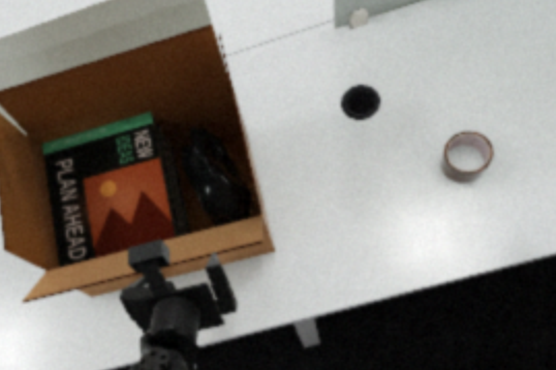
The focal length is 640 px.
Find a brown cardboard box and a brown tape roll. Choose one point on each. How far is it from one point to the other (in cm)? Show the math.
Brown cardboard box: at (60, 102), depth ≈ 112.7 cm
Brown tape roll: at (474, 137), depth ≈ 119.8 cm
Difference across the image ≈ 76.4 cm
Depth difference = 119.8 - 112.7 = 7.1 cm
Straight-line distance = √(difference across the image² + depth difference²) = √(76.4² + 7.1²) = 76.7 cm
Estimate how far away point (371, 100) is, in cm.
130.1
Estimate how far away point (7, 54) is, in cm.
120.1
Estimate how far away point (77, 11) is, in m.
1.13
